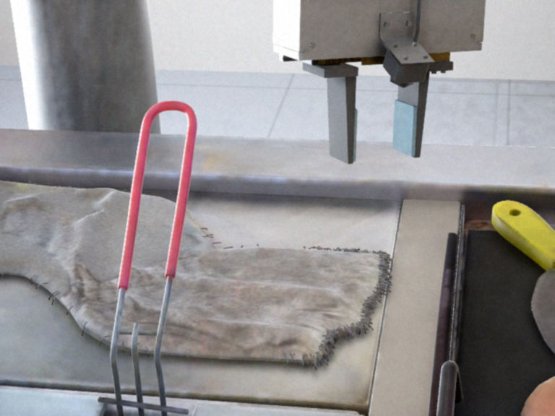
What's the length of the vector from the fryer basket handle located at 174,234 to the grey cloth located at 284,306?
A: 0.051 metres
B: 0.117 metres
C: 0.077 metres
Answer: B
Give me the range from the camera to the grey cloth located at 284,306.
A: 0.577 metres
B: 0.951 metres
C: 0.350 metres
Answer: B
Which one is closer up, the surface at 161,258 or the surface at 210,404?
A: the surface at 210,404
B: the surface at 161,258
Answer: A
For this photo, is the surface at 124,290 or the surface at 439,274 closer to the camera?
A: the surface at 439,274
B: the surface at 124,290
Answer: B
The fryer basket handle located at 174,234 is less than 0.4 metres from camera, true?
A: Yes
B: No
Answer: B
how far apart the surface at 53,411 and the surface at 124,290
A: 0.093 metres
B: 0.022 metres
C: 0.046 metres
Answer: A
